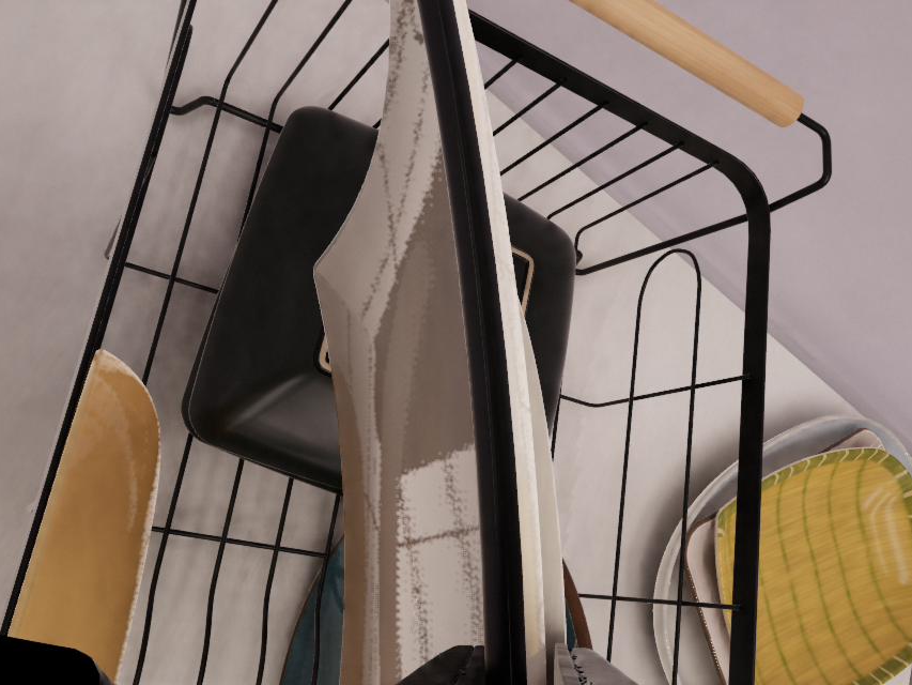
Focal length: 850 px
You point straight at the black wire dish rack at (657, 19) after moving 0.060 m right and 0.022 m up.
The horizontal offset in the image from the tool tip to the round yellow-orange disc at (73, 591) is 0.106 m left.
Depth-wise, along the approach, the black wire dish rack at (657, 19) lies in front of the fingers by 0.328 m.
